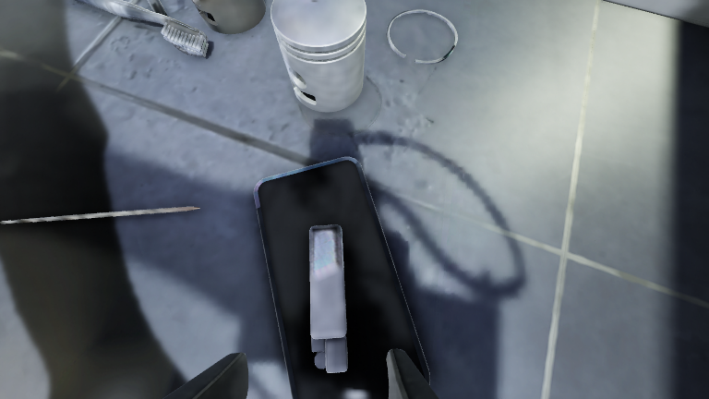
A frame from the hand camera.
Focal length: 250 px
Input: How much further along its pointing direction must the tool tip go to reach the level of pixel (168, 28)?
Output: 164 millimeters
Input: Determine the lateral and vertical displacement of the end effector required to align it with the grey toothbrush seen at (198, 44) in the gripper's frame.
Output: left: 115 millimeters / up: 149 millimeters
Input: Looking at this wrist-camera photo, should the end effector go up or down to be pointed right at the grey metal piston seen at (329, 44)?
Output: up
Input: how far is pixel (168, 65) away from the gripper tips
Output: 258 millimeters
Input: In the wrist view, how should the gripper be shifted to sit in line with pixel (315, 39)?
Output: left: 11 millimeters / up: 127 millimeters
